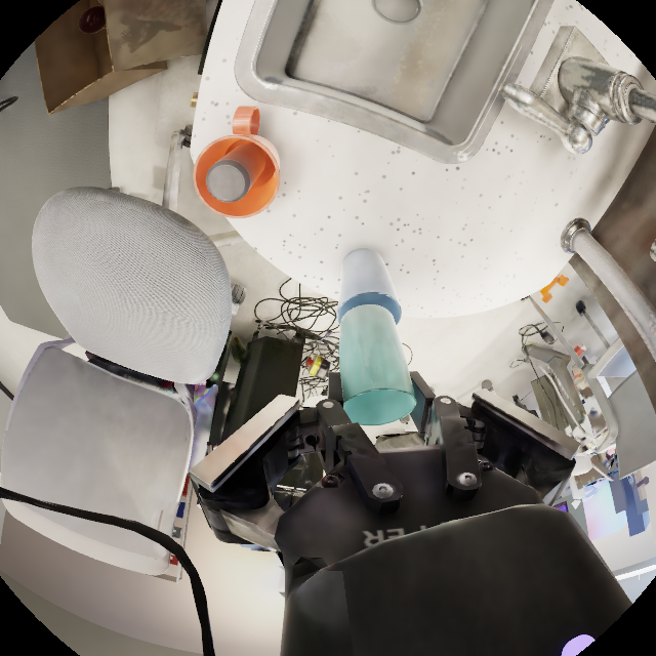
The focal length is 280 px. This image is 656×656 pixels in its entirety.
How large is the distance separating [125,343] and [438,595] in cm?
63.9

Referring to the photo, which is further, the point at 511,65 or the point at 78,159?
the point at 78,159

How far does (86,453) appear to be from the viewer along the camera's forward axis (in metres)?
0.43

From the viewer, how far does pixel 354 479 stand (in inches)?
2.93

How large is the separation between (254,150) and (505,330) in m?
1.34

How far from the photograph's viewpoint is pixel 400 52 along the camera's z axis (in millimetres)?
155

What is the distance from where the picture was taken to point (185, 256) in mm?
359

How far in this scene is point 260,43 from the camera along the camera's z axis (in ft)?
0.37

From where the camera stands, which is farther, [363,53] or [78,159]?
[78,159]

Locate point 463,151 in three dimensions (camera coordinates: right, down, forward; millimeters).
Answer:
(102, -133, 167)

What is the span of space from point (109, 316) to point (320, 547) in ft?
1.84

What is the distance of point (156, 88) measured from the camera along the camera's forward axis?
0.46 meters

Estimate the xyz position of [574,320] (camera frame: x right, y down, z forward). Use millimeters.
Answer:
(1295, -40, 1093)

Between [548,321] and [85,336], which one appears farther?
[548,321]

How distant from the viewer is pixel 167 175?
21.32 inches

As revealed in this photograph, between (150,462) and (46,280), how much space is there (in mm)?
444

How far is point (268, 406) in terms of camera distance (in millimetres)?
109
